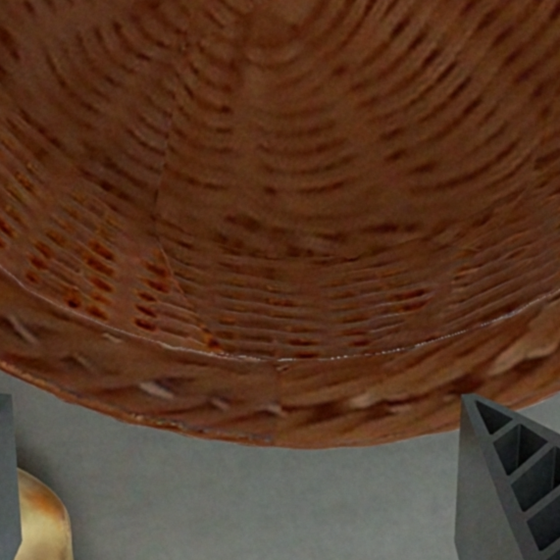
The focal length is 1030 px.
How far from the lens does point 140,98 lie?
0.821 feet

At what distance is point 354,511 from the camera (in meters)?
0.27

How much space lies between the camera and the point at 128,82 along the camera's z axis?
0.820 feet

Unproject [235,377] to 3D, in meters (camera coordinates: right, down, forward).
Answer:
(-0.009, 0.019, 0.199)

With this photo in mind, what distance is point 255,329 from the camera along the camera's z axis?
0.749 ft

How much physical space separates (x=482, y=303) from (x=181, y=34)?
0.314 feet

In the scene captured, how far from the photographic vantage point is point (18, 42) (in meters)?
0.25

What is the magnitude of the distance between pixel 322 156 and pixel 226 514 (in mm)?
100

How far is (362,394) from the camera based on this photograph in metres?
0.20

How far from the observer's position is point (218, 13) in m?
0.24

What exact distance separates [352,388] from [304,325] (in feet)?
0.12

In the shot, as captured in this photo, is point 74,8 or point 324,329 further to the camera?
point 74,8

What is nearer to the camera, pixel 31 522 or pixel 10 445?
pixel 10 445

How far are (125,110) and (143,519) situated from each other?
0.11 metres

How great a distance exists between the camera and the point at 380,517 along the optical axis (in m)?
0.27

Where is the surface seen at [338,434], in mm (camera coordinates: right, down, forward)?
(11, 30, 196)

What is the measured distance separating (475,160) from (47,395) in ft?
0.42

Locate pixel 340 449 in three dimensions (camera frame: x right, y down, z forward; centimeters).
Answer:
(1.6, 4.4, 26.8)

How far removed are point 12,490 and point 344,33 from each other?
0.13 m

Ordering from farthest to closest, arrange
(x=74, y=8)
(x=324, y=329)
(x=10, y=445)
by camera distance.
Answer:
(x=74, y=8) > (x=324, y=329) > (x=10, y=445)

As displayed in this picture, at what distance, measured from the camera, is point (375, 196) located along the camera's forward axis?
248mm

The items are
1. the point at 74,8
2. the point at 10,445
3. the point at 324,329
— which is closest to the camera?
the point at 10,445
